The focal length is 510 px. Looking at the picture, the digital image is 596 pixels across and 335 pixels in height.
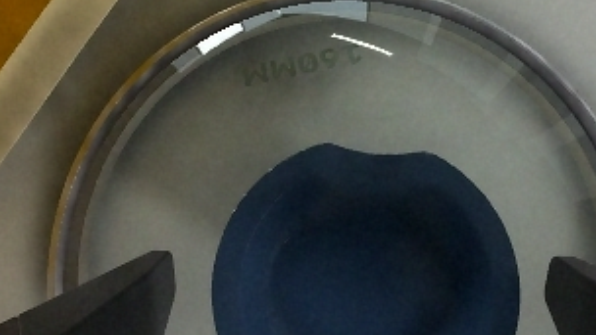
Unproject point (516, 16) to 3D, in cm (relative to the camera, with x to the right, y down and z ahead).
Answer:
(7.1, -4.9, 16.4)

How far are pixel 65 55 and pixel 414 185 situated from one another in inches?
2.76

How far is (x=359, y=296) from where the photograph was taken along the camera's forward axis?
0.107 metres

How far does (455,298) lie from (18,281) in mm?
131

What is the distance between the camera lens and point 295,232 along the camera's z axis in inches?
4.30

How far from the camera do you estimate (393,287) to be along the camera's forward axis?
0.107 m

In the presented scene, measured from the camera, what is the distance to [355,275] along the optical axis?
0.108m

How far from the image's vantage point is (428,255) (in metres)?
0.108

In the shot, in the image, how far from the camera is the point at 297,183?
0.335 feet

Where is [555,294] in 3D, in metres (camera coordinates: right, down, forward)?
(0.053, 0.026, 0.100)

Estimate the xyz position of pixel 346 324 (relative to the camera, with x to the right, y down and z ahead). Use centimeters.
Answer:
(1.1, 3.4, 10.6)

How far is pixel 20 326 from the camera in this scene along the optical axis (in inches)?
2.79

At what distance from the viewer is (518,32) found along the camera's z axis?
0.535ft

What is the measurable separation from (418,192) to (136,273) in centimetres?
5.7

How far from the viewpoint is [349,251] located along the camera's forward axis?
108 millimetres

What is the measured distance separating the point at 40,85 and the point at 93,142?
0.205 ft
